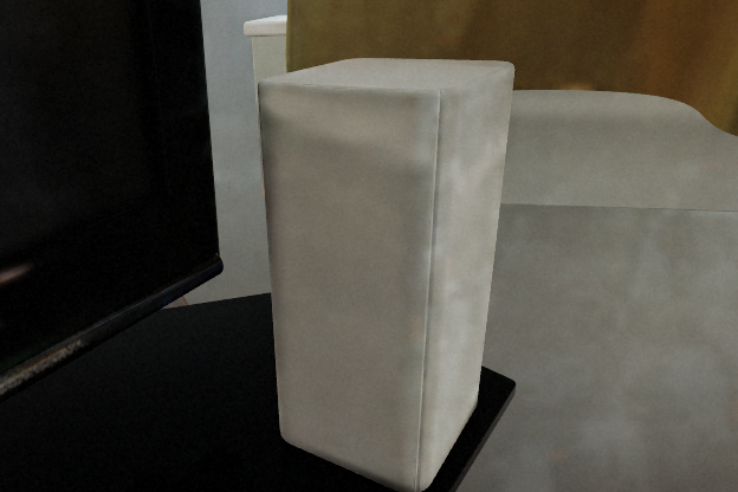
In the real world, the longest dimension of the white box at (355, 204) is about 0.219 m.
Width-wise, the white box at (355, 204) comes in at 0.122 m.
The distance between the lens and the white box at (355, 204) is 0.262 m.
